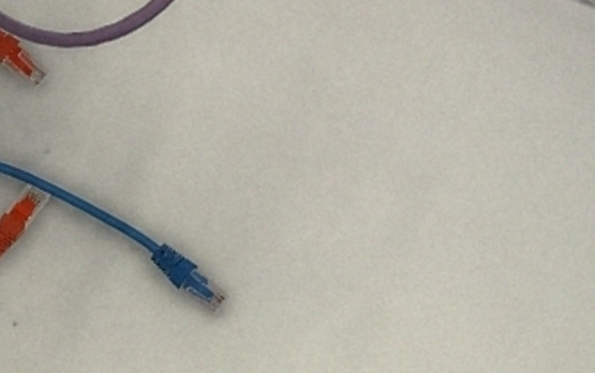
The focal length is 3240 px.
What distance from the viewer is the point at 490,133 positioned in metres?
1.683

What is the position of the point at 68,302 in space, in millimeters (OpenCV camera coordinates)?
(-114, 57, 1607)

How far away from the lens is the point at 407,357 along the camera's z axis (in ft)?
5.315

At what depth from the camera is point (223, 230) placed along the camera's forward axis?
5.369ft

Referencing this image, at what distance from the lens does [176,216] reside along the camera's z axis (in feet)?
5.368

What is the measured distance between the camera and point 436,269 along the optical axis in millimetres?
1644

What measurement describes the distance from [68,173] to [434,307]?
19.7cm

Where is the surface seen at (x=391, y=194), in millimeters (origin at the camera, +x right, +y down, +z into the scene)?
(48, 4, 1659)

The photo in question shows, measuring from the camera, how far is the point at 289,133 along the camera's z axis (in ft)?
5.466

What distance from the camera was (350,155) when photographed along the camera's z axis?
65.57 inches

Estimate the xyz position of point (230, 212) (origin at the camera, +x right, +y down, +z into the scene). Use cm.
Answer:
(-3.4, 1.3, 164.1)

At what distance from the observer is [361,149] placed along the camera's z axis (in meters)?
1.668

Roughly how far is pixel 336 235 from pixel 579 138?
14.4 centimetres

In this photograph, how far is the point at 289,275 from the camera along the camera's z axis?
1.631 m
